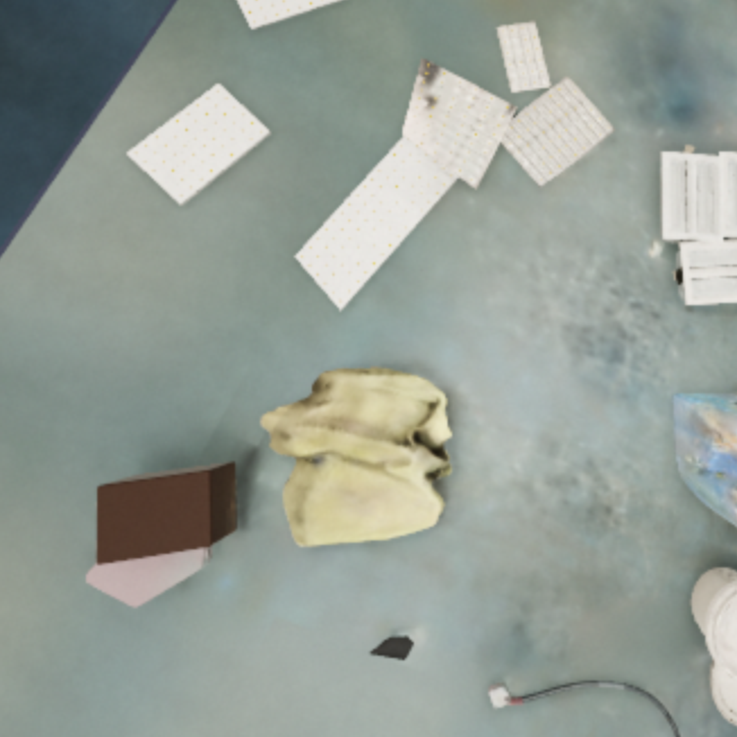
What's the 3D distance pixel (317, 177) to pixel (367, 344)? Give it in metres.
It's about 0.279 m.

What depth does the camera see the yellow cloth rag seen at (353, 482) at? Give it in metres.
That's 0.809 m.

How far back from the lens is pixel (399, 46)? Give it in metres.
I'd say 0.827 m.

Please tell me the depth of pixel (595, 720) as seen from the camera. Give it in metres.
Roughly 0.758 m from the viewpoint.

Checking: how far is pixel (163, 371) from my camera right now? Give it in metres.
Approximately 0.907 m.

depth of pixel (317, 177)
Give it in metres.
It's roughly 0.858 m from the lens.

